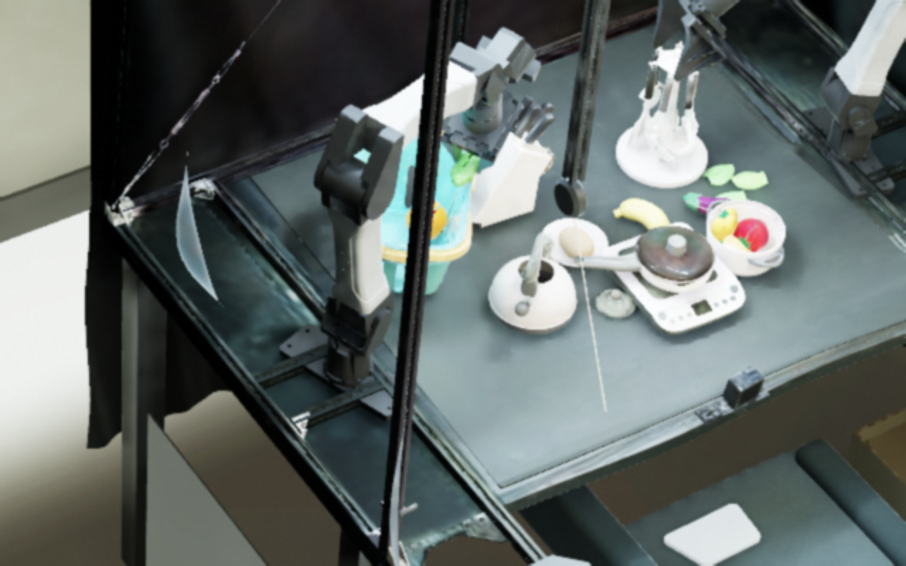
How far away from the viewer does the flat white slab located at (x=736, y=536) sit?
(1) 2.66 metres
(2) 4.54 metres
2
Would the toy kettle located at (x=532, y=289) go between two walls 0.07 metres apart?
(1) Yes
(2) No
2
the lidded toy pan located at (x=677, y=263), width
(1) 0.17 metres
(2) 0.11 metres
2
